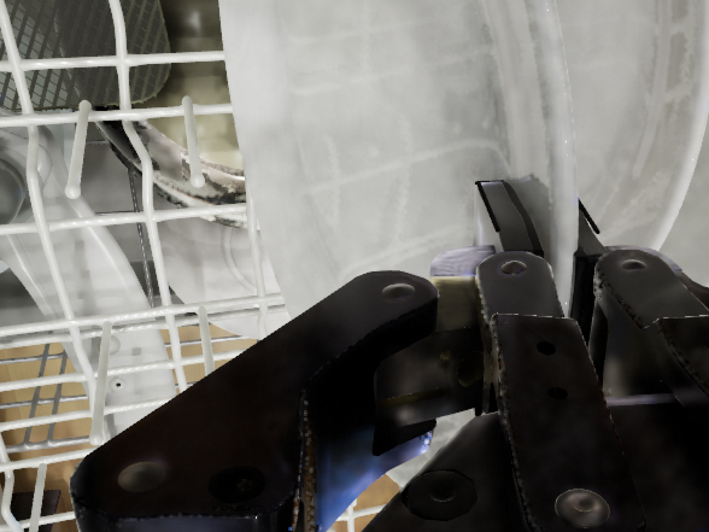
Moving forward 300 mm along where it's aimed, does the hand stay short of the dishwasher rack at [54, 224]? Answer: nope
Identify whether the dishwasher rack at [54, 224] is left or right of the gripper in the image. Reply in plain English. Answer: For the dishwasher rack at [54, 224], it's left.
